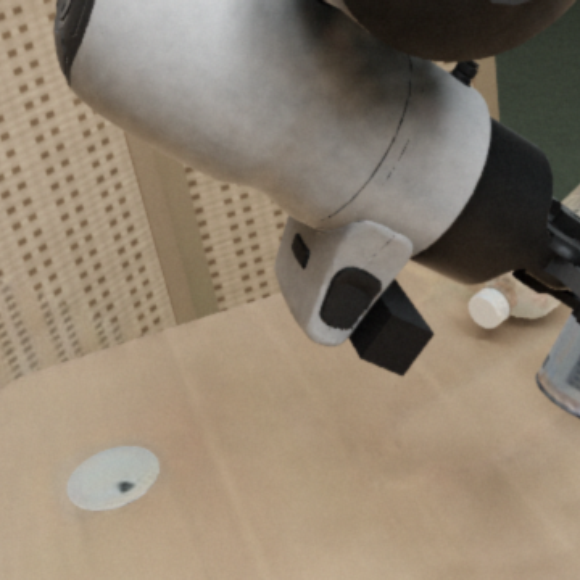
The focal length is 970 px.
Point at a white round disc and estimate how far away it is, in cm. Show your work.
Position in the image: (120, 480)
Endpoints: (69, 500), (156, 457)
Apparent span = sqrt((156 - 69)^2 + (500 - 457)^2) = 97 px
Actual span: about 7.2 cm
Depth = focal length * actual span / apparent span = 970 * 7.2 / 97 = 72.0 cm
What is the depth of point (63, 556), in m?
0.67
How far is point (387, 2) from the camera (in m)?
0.29
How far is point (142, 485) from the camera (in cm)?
71.5
